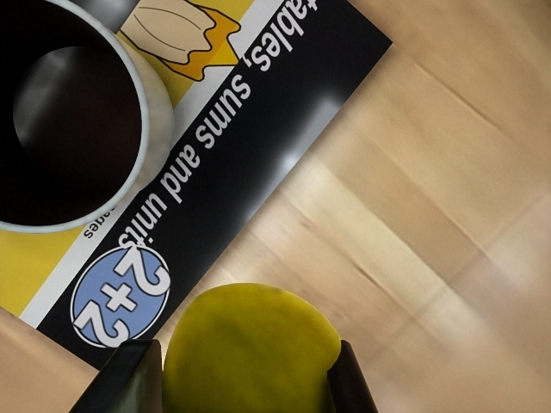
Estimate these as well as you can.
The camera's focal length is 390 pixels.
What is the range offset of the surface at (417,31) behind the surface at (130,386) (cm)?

13 cm

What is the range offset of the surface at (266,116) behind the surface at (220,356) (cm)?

13 cm

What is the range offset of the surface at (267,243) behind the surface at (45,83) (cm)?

4 cm

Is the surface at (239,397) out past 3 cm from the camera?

yep

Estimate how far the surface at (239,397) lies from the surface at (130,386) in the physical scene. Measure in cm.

2 cm

